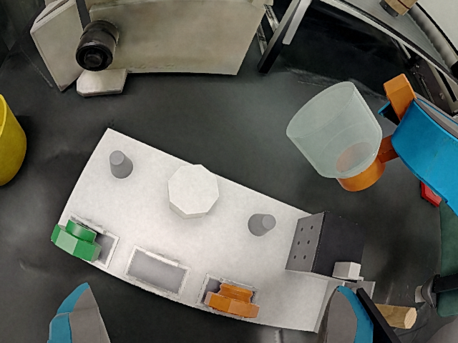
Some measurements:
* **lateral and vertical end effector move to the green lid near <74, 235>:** left by 11.9 cm; up by 1.1 cm
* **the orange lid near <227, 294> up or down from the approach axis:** down
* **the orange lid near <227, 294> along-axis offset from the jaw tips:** 5.2 cm
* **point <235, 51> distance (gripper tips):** 26.8 cm
